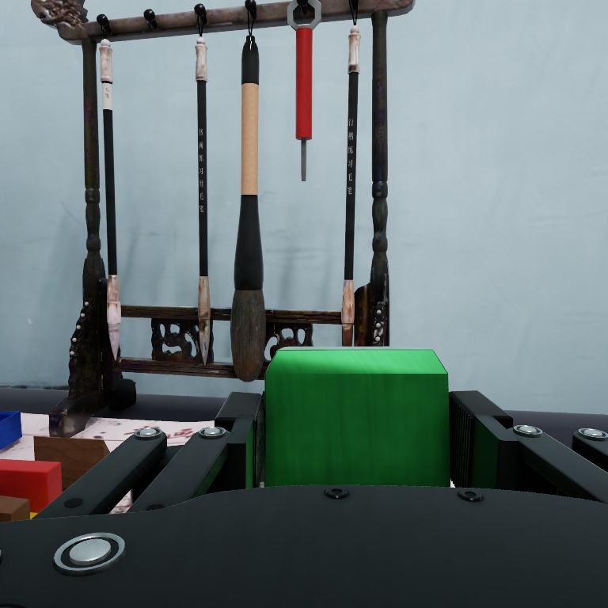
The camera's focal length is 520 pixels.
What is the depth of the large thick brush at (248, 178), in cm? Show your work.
Physical size ≈ 28.5 cm
Opposite edges: (248, 11), (248, 382)
Apparent size = 382 − 11 = 371 px
Distance from the camera = focal length × physical size ÷ apparent size = 520 × 28.5 ÷ 371 = 39.9 cm
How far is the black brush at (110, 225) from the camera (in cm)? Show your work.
Physical size ≈ 27.2 cm
Opposite edges: (105, 30), (115, 360)
Apparent size = √((115 − 105)² + (360 − 30)²) = 330 px
Distance from the camera = focal length × physical size ÷ apparent size = 520 × 27.2 ÷ 330 = 42.9 cm
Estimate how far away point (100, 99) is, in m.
0.573
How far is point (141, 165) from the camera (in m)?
0.574
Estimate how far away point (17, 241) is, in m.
0.605
